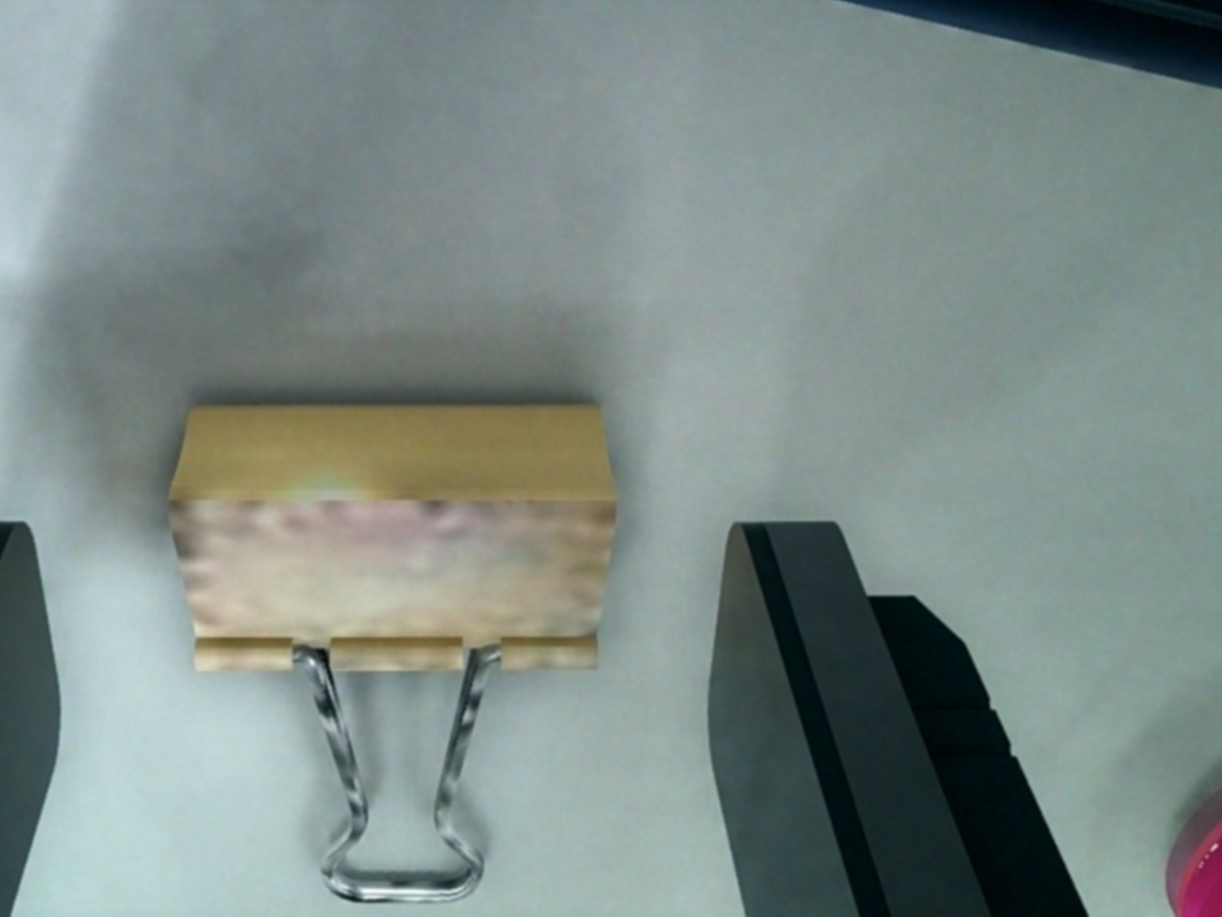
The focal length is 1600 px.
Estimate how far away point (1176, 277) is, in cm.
11.9
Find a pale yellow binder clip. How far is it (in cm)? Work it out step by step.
Position in the image: (417, 567)
Edges: (194, 654), (598, 654)
Apparent size = 598 - 194 = 404 px
Physical size ~ 3.2 cm
Depth = focal length * physical size / apparent size = 1600 * 3.2 / 404 = 12.7 cm
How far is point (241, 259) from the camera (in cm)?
11.8
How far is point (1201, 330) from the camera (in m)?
0.12
